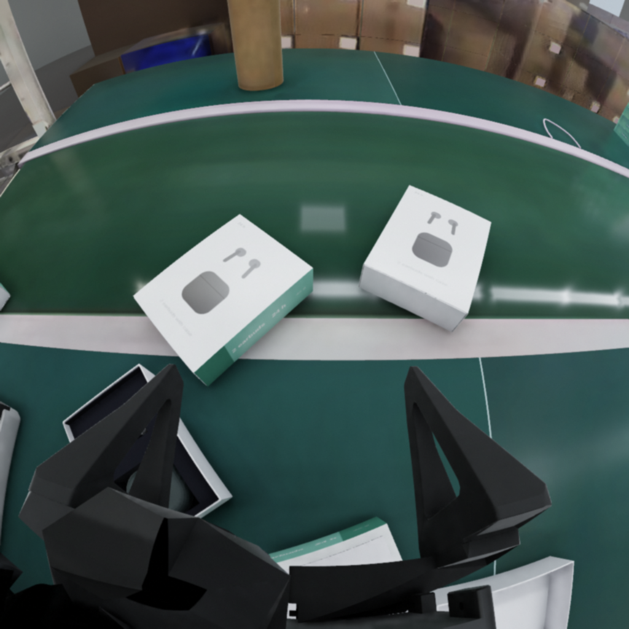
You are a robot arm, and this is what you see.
<question>how far ahead along the gripper direction is the point at <320, 182>
Answer in mm.</question>
<answer>304 millimetres</answer>
<question>How much approach distance remains between the fingertips and the point at <185, 261>? Answer in mm.</question>
<answer>151 millimetres</answer>
<question>Would you say the point at <348, 242> is left or right of the gripper?</question>
<answer>right</answer>
<question>if the hand moves 450 millimetres straight ahead, does it still fall short of the point at <348, 242></question>
<answer>no</answer>
<question>In order to align with the point at <320, 182>, should the arm translate left or right?</question>
<answer>right</answer>
<question>Tell me the sideways offset of the point at <185, 261> relative to the end effector. Answer in mm.</question>
<answer>left 104 millimetres</answer>
